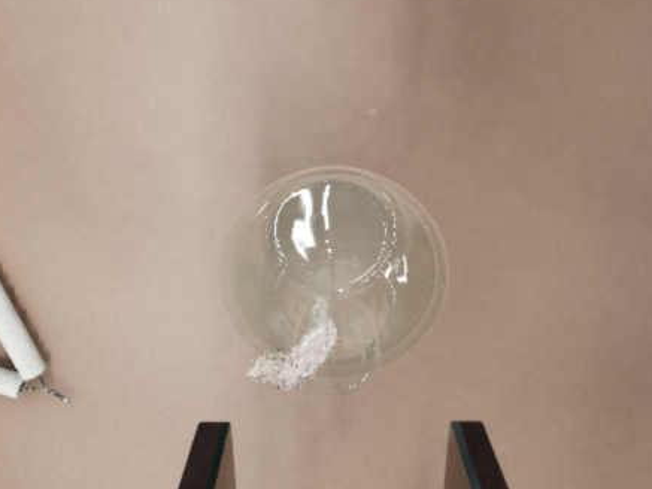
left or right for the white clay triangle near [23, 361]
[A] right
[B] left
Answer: B
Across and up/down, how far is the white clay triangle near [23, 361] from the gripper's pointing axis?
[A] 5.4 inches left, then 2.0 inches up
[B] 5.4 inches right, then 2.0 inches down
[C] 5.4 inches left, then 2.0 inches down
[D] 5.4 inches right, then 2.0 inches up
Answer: C
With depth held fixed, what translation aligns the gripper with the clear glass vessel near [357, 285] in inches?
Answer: 0.2 inches right, then 0.8 inches up
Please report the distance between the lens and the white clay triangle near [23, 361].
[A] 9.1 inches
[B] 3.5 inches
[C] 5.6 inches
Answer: A
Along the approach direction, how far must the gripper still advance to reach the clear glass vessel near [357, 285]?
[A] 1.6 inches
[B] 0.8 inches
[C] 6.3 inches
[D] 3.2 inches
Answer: A
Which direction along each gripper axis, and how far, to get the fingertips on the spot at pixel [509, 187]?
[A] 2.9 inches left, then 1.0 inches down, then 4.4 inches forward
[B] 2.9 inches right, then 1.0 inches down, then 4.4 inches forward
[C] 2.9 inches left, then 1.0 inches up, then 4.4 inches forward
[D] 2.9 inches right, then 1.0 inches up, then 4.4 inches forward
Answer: D
